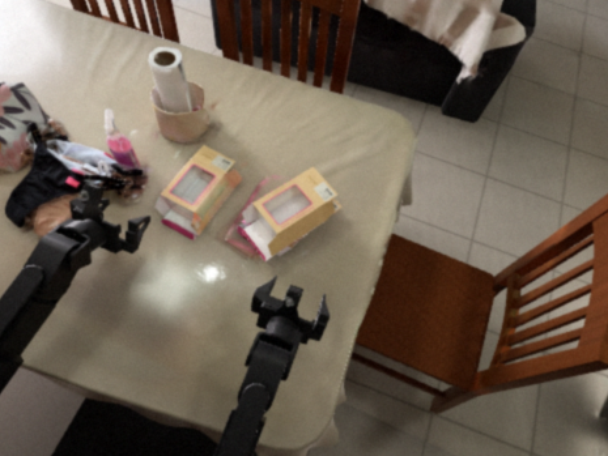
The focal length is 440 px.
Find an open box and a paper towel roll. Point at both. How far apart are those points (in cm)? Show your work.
Open box: at (185, 197), depth ~ 99.8 cm
Paper towel roll: at (169, 79), depth ~ 97.6 cm
Offset in the image plane ~ 26.5 cm
Depth offset = 99.8 - 97.6 = 2.2 cm
Total distance = sqrt(offset in the image plane**2 + depth offset**2) = sqrt(26.5**2 + 2.2**2) = 26.6 cm
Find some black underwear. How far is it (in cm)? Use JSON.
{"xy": [55, 177], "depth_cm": 97.4}
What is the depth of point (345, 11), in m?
1.158
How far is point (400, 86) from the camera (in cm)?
221.0
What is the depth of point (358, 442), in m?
1.584
